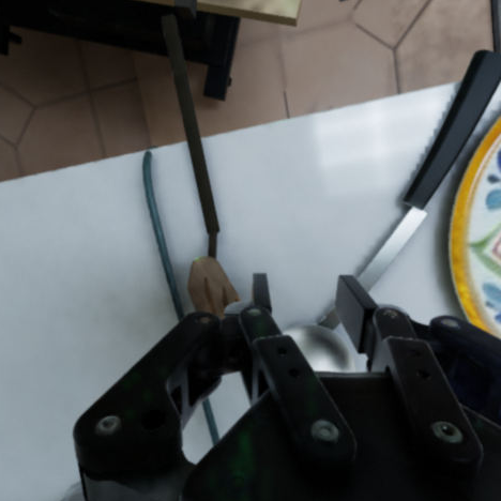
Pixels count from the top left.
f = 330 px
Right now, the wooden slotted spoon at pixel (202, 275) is 9.5 cm from the gripper tips.
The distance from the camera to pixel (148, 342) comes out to 30.1 cm.
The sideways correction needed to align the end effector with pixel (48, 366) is 22.1 cm to the left.
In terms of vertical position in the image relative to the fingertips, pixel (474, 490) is further down.
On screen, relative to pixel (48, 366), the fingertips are higher.
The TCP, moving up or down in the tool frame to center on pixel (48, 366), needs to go 13.6 cm down.
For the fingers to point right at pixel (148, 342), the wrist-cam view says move down.
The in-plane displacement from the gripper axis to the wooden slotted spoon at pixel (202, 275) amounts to 6.0 cm to the left and 2.1 cm down.
